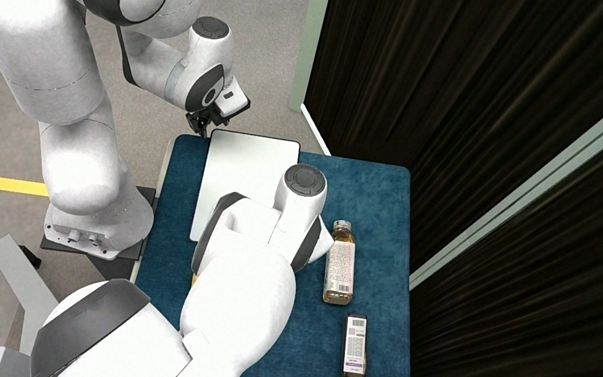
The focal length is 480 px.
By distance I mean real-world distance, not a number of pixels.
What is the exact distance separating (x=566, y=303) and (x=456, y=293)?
1.629 ft

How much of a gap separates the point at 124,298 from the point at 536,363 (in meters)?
0.697

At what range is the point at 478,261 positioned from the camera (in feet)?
3.962

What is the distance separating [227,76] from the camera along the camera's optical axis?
98.4 centimetres

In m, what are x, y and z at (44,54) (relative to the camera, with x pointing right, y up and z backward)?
(-0.287, 0.149, -0.536)

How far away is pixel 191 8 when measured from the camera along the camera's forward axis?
67.9 centimetres

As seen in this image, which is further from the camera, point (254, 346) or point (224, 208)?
point (224, 208)

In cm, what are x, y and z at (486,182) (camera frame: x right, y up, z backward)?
(44.9, 1.4, -116.3)

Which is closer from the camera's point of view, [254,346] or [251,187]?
[254,346]

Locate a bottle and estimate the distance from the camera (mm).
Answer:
(338, 261), 1041 mm

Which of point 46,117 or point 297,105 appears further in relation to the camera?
point 297,105

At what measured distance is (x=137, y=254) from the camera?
3.378 feet

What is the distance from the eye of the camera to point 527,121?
3.234 ft

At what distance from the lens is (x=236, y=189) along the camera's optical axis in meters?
1.139

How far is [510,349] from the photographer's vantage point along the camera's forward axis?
2.952 feet

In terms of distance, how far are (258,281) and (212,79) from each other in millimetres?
526

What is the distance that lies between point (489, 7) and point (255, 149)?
0.607 m

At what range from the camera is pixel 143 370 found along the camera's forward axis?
15.59 inches
